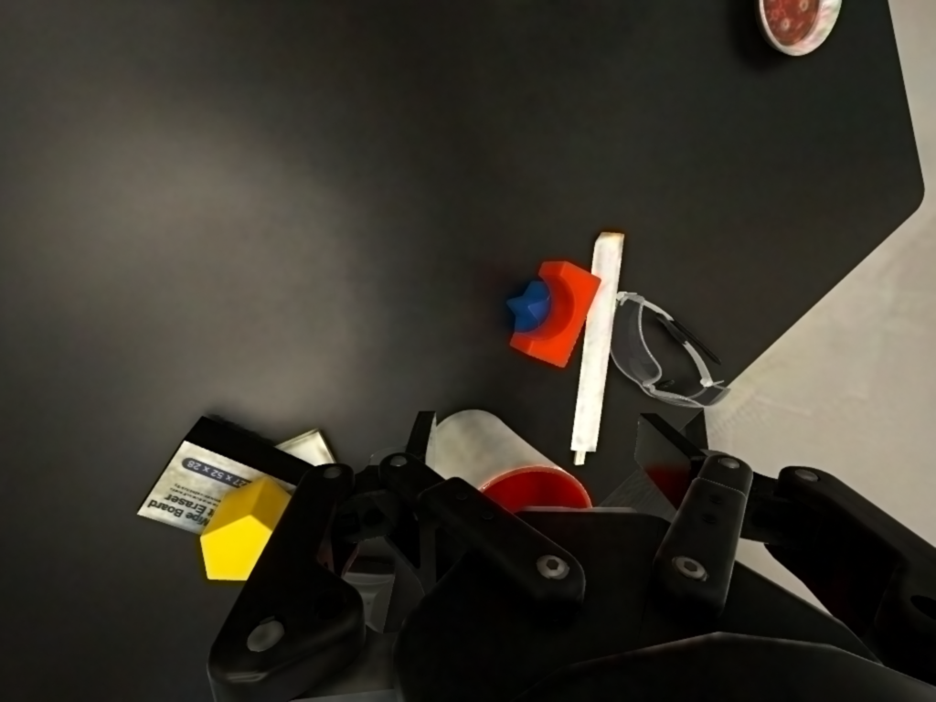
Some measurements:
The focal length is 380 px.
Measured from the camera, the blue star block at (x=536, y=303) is 257 millimeters away.
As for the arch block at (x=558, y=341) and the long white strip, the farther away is the long white strip.
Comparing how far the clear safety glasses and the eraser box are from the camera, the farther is the clear safety glasses.
